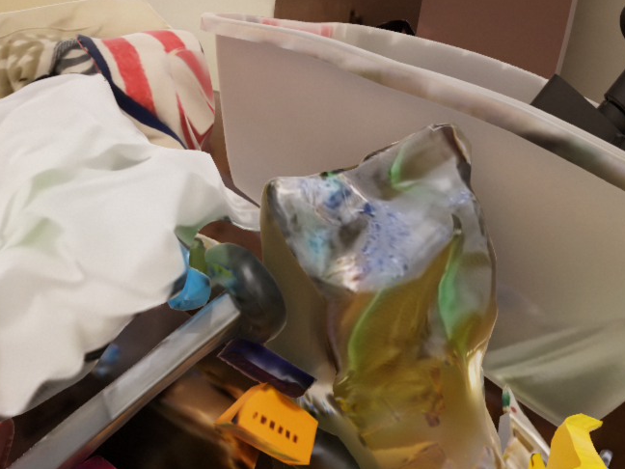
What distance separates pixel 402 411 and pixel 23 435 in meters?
0.17

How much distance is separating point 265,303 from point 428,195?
83 mm

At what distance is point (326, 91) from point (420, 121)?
68mm

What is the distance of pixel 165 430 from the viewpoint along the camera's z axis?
0.451 feet

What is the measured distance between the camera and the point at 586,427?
0.12 metres

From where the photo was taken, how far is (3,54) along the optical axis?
267mm

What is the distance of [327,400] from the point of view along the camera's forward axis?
164mm

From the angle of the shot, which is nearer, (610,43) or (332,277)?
(332,277)

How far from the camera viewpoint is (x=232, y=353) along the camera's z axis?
6.17 inches

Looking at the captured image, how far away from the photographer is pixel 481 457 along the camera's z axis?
0.458 feet

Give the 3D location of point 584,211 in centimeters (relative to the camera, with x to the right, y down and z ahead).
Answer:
(12.7, -1.0, 14.4)

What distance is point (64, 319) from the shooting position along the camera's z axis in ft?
0.29

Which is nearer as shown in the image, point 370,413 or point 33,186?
point 33,186

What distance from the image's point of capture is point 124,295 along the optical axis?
106 mm

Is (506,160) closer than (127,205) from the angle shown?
No

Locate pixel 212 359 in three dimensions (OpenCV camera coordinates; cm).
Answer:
(-5.2, 6.6, 18.6)

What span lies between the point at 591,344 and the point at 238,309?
0.601 ft
